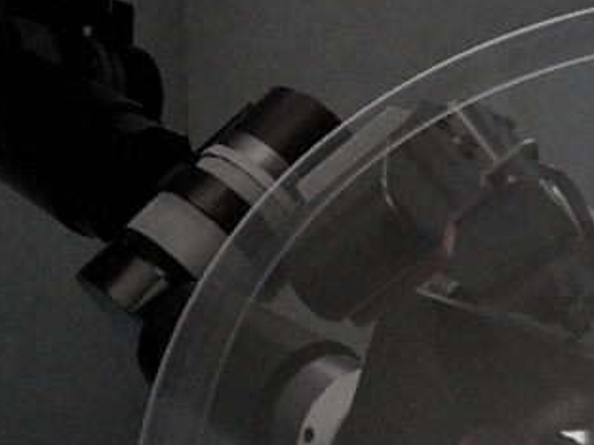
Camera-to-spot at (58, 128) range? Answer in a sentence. I'd estimate 47.5 centimeters.
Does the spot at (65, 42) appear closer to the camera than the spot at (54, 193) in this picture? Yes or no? no
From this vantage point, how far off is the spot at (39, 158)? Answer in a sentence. That's 47.7 centimeters.
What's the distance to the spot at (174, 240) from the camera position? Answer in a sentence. Its depth is about 40.0 centimeters.
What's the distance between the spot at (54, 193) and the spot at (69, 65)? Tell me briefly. approx 17.8 centimeters
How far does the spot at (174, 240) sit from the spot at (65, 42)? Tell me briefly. Best guess: 28.8 centimeters.
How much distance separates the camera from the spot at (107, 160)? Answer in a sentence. That's 45.5 centimeters.
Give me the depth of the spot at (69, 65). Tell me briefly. 62.7 centimeters.
